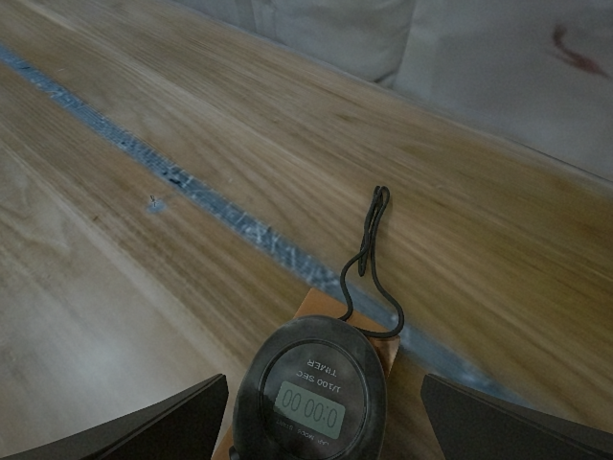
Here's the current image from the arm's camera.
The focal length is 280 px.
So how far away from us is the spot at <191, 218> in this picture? 0.234 metres
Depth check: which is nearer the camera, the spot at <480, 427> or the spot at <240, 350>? the spot at <480, 427>
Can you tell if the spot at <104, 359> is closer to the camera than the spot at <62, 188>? yep
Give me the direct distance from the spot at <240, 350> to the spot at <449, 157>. 0.260 metres
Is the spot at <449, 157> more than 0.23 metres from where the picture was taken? yep
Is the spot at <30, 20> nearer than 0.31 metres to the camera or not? nope
